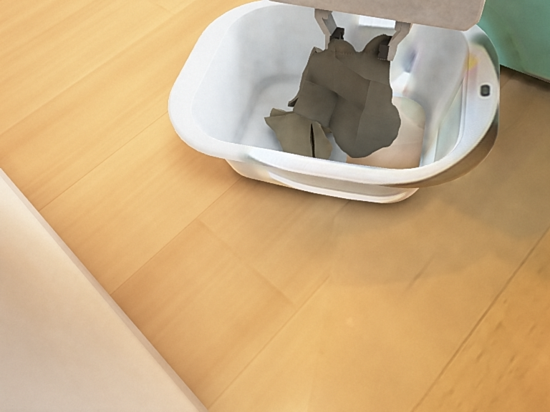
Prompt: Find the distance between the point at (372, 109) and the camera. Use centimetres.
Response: 44.8

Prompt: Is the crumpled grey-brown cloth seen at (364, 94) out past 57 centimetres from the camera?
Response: No.

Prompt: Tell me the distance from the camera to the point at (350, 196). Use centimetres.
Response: 52.4

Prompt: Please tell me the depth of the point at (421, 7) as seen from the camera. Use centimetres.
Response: 35.2

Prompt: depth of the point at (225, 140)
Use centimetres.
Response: 58.3

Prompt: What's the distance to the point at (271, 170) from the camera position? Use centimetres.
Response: 51.3

